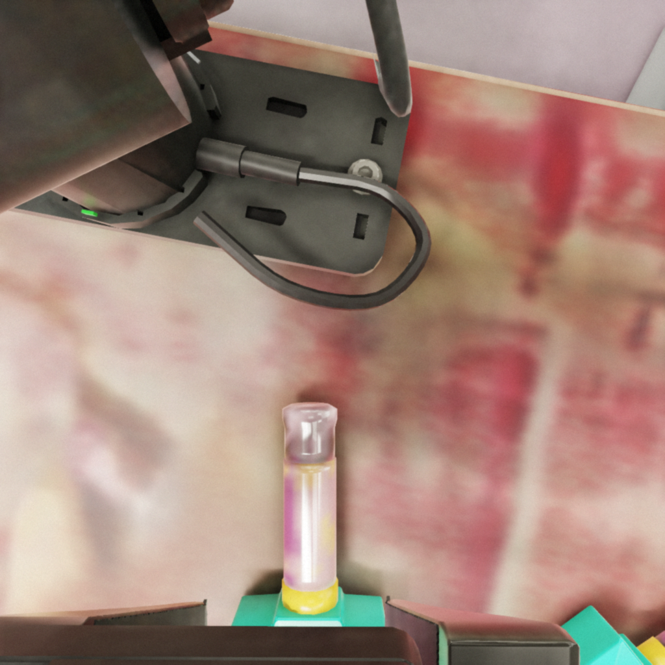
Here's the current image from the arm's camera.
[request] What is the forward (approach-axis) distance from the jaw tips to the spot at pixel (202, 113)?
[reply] roughly 1.0 inches
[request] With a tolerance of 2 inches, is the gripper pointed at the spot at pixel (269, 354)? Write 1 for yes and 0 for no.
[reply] 0
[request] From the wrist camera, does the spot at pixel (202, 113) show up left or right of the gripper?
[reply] left
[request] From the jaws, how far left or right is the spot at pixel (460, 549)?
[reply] right: 2.4 inches
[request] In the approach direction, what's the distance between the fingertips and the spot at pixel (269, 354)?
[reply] roughly 2.9 inches
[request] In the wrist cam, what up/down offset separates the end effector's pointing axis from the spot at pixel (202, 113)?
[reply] up: 6.1 inches
